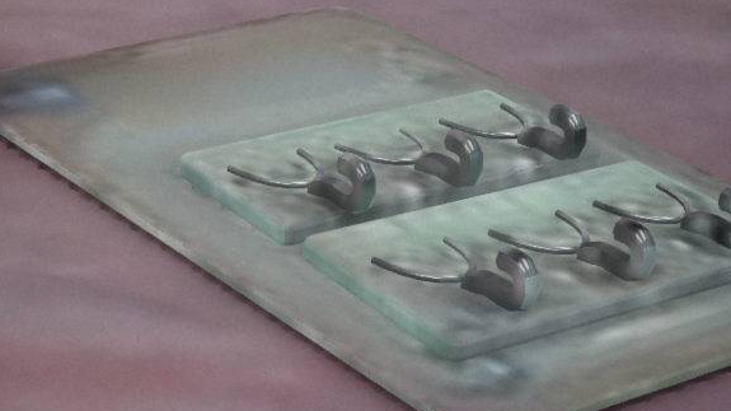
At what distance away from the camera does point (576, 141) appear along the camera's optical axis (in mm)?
456

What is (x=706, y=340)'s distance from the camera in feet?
1.32

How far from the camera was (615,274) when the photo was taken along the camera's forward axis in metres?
0.41

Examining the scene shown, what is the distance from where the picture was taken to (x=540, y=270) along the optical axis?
41.4cm

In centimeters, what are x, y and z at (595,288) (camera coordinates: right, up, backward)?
(3.8, -1.4, -40.8)

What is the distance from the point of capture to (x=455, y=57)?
20.71 inches

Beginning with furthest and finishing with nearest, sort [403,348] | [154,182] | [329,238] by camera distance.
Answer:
1. [154,182]
2. [329,238]
3. [403,348]

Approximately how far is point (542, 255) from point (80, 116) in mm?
111

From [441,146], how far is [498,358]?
81mm

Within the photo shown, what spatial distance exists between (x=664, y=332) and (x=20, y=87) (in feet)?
0.52

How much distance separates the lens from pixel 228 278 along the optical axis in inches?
16.46

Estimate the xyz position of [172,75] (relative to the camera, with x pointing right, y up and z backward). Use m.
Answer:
(-0.040, 0.027, -0.508)

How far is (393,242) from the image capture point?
0.42 metres

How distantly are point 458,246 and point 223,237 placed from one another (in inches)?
1.70

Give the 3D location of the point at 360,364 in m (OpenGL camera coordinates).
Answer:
(-0.001, -0.025, -0.389)

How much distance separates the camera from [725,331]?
40.5 centimetres

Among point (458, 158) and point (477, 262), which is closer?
point (477, 262)

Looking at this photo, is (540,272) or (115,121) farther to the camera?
(115,121)

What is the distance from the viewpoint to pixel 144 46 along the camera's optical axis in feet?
1.72

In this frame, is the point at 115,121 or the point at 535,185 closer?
the point at 535,185

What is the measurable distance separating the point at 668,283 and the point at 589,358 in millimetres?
27

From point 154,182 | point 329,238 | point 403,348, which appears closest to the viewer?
point 403,348

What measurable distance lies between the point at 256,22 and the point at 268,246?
123 mm
